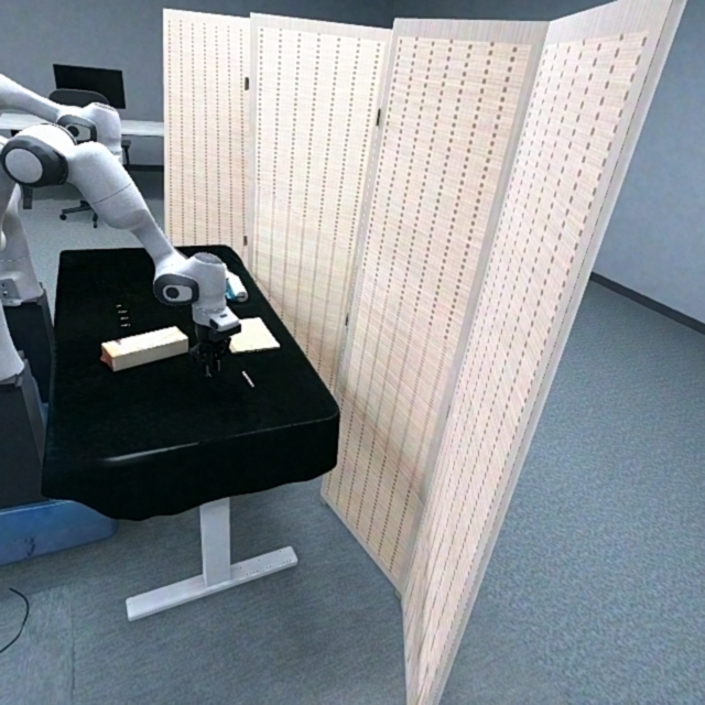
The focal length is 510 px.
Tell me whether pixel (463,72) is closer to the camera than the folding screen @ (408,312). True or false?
true
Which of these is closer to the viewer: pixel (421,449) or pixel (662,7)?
pixel (662,7)
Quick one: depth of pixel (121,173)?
approximately 114.9 centimeters
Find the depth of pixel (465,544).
approximately 103.5 centimeters
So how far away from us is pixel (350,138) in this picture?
approximately 195.2 centimeters
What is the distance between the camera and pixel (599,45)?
approximately 68.0 centimeters
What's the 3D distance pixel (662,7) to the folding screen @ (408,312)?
approximately 96.9 centimeters
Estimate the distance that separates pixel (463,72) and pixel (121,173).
approximately 79.5 centimeters
